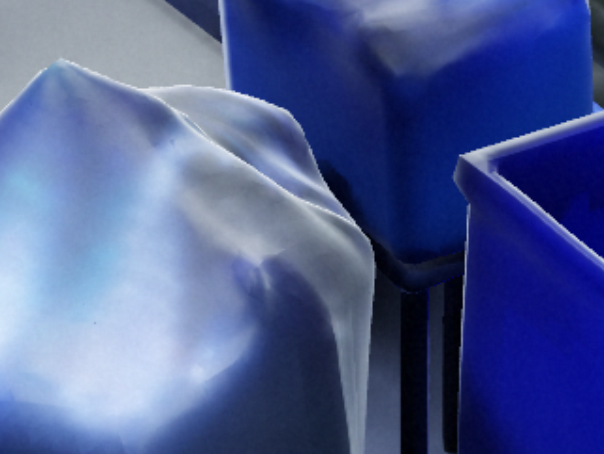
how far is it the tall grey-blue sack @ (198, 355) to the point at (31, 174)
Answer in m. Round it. about 0.2 m
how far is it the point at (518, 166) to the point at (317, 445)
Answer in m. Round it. about 0.3 m
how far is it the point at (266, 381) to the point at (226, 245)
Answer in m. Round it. about 0.1 m
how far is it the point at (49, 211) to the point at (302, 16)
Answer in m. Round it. about 0.4 m
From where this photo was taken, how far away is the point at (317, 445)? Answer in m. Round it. about 3.4 m
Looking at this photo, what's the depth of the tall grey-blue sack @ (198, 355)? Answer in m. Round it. about 3.3 m
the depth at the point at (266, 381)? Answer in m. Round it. about 3.3 m
